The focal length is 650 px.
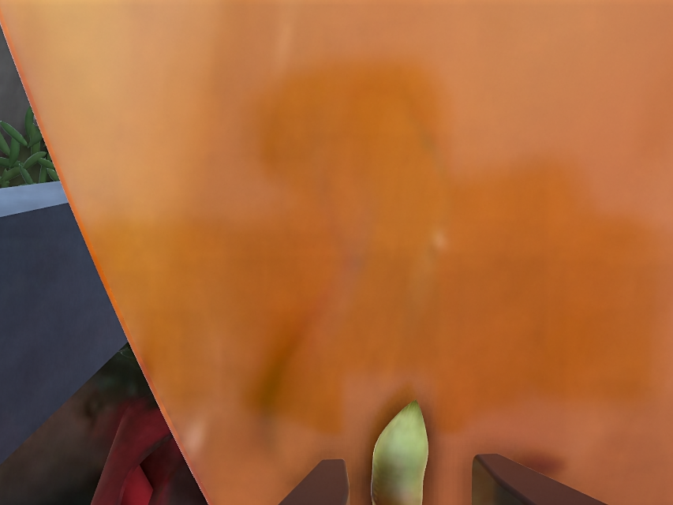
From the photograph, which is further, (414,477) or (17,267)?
(17,267)

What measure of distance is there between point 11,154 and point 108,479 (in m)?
0.43

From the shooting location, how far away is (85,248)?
0.51 m

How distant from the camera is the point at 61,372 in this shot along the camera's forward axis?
18.11 inches

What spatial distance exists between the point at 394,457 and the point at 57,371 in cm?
39.9

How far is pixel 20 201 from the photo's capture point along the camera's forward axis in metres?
0.49

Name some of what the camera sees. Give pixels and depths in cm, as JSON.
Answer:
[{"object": "green pod", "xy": [392, 450], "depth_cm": 11.3}]

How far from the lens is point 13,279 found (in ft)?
1.28

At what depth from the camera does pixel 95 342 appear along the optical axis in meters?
0.52

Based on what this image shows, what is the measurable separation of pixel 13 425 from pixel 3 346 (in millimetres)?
50

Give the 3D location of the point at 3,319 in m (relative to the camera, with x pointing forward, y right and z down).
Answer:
(0.380, -0.194, 0.039)

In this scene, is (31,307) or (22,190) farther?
(22,190)

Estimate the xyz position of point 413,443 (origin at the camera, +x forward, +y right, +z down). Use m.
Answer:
(0.114, 0.014, 0.034)

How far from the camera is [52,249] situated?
0.45 meters

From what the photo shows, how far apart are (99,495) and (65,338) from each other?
1.020ft

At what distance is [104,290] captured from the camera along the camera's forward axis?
0.55m

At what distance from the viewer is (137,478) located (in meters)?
0.90

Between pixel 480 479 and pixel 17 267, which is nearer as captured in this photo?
pixel 480 479
